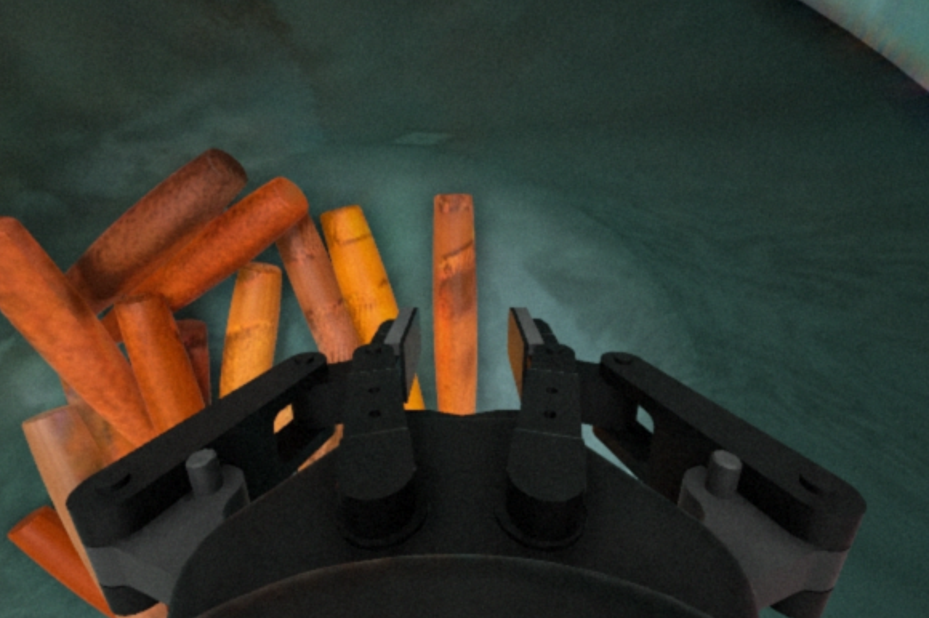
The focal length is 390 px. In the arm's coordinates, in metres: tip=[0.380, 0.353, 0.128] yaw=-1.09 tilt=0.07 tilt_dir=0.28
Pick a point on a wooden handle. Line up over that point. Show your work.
Wooden handle: at (452, 381)
Spot straight below the gripper: (462, 291)
Offset right in the picture ≈ -0.006 m
Offset up in the picture ≈ -0.058 m
Picture right, in the arm's axes = (cos(yaw), sin(yaw)) = (cos(-1.09), sin(-1.09)) = (0.462, -0.887)
Picture up, in the arm's axes = (-sin(yaw), cos(yaw)) = (0.887, 0.462)
Move = offset right * picture right + offset up * picture up = -0.006 * (0.462, -0.887) + (-0.058) * (0.887, 0.462) = (-0.054, -0.021) m
New position = tip + move = (0.380, 0.353) + (-0.054, -0.021) = (0.326, 0.332) m
Length of the move = sqrt((-0.054)^2 + (-0.021)^2) = 0.058 m
Lined up before the move (within 0.02 m)? 0.058 >= 0.02, so no
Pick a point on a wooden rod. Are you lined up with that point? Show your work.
Wooden rod: at (13, 279)
Spot straight below the gripper: (462, 291)
Offset right in the picture ≈ -0.196 m
Offset up in the picture ≈ 0.021 m
Picture right, in the arm's axes = (cos(yaw), sin(yaw)) = (cos(-1.09), sin(-1.09)) = (0.462, -0.887)
Picture up, in the arm's axes = (-sin(yaw), cos(yaw)) = (0.887, 0.462)
Move = offset right * picture right + offset up * picture up = -0.196 * (0.462, -0.887) + 0.021 * (0.887, 0.462) = (-0.072, 0.184) m
New position = tip + move = (0.380, 0.353) + (-0.072, 0.184) = (0.308, 0.537) m
Length of the move = sqrt((-0.072)^2 + 0.184^2) = 0.198 m
Lined up (within 0.02 m)? 0.198 >= 0.02, so no
